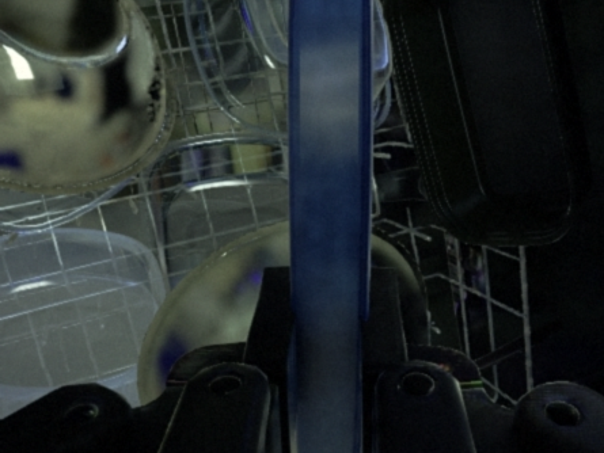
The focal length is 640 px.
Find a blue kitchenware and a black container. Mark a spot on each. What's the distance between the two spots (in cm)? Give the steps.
Blue kitchenware: pixel (335, 27), depth: about 10.1 cm
Black container: pixel (497, 23), depth: about 49.9 cm
Offset across the image: about 18.6 cm
Depth offset = 49.9 - 10.1 = 39.8 cm
Straight-line distance = sqrt(offset across the image^2 + depth offset^2) = sqrt(18.6^2 + 39.8^2) = 43.9 cm
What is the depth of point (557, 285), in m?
1.110
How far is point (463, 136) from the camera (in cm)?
56.1
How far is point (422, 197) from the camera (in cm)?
64.8
